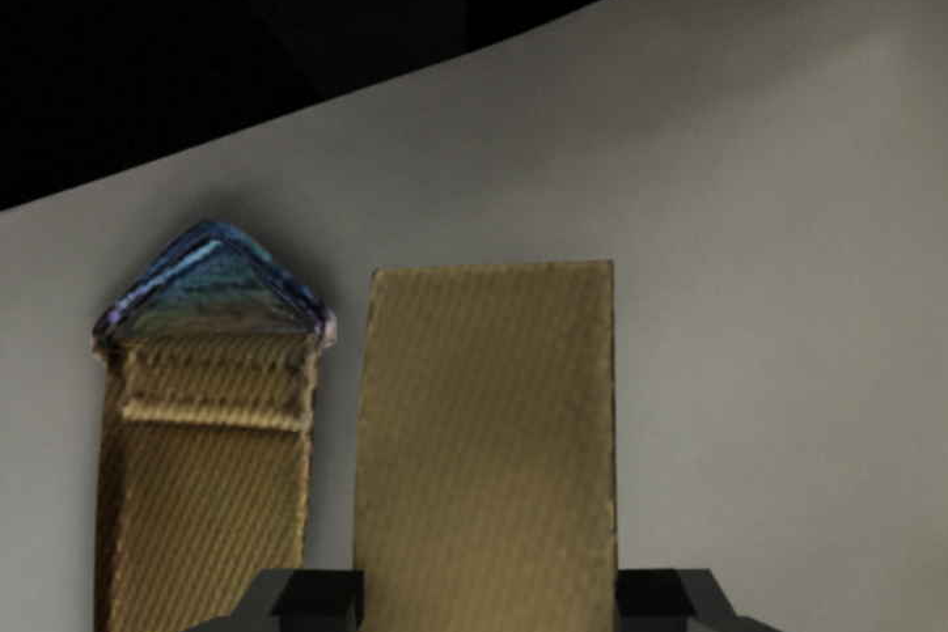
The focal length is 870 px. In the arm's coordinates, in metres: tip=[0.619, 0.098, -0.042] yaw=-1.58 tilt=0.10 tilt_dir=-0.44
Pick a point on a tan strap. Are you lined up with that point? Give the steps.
Tan strap: pixel (210, 516)
Going straight down, the gripper lands at: (480, 509)
Error right in the image ≈ -0.054 m
Error up in the image ≈ 0.002 m
Image right, in the arm's axes = (cos(yaw), sin(yaw)) = (cos(-1.58), sin(-1.58)) = (-0.009, -1.000)
Image up, in the arm's axes = (-sin(yaw), cos(yaw)) = (1.000, -0.009)
Move = error right × image right + error up × image up = -0.054 × (-0.009, -1.000) + 0.002 × (1.000, -0.009) = (0.002, 0.054) m
Target = tip + move = (0.619, 0.098) + (0.002, 0.054) = (0.621, 0.152) m
Length of the move = √(0.002² + 0.054²) = 0.054 m
Lined up (within 0.02 m)? 0.054 ≥ 0.02, so no
